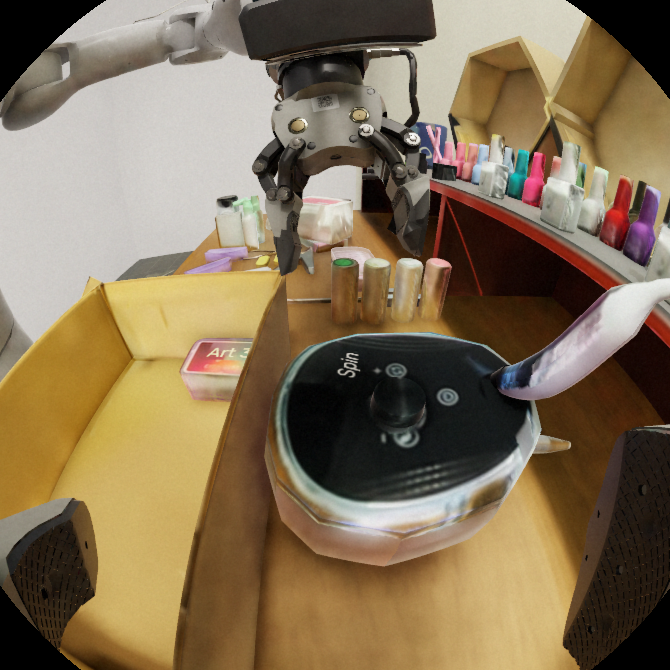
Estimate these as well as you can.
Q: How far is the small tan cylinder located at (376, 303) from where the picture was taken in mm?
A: 340
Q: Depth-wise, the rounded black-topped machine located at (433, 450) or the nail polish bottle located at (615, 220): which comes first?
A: rounded black-topped machine
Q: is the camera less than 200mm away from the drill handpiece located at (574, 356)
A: Yes.
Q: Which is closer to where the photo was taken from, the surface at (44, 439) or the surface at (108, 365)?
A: surface at (44, 439)
